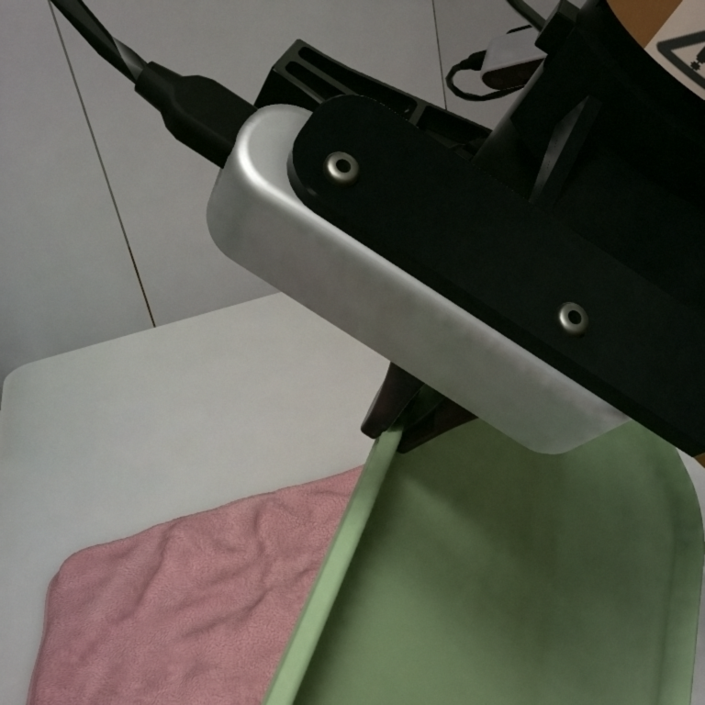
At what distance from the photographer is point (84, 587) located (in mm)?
725

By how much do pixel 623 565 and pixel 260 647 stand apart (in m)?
0.295

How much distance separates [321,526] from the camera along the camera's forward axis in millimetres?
737

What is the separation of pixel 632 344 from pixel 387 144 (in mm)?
53

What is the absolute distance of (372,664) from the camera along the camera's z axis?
0.892 ft

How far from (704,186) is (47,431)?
866mm

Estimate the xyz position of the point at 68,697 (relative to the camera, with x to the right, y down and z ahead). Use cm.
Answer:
(-19.4, 23.5, 63.3)

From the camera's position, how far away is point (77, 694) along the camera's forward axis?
25.00 inches

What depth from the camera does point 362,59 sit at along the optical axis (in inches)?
41.03

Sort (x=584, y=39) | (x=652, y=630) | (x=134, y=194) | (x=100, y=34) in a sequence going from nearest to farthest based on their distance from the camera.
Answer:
(x=100, y=34) → (x=584, y=39) → (x=652, y=630) → (x=134, y=194)

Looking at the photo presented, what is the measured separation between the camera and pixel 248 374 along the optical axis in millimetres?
982

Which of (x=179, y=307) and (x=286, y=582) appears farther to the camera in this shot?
(x=179, y=307)

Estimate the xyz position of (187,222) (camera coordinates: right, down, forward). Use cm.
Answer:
(-19.0, -15.0, 107.2)

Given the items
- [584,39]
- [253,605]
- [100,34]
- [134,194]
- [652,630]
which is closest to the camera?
[100,34]

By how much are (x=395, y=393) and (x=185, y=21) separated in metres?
0.813

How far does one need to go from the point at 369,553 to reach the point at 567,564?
5.69 inches

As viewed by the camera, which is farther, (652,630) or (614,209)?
(652,630)

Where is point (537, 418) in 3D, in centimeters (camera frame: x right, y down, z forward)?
(3.3, 1.2, 16.4)

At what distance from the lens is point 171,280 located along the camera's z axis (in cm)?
109.9

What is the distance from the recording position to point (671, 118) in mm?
181

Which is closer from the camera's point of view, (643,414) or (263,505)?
(643,414)

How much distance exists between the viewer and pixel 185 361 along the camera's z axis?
1029mm

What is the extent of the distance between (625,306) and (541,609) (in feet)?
0.774
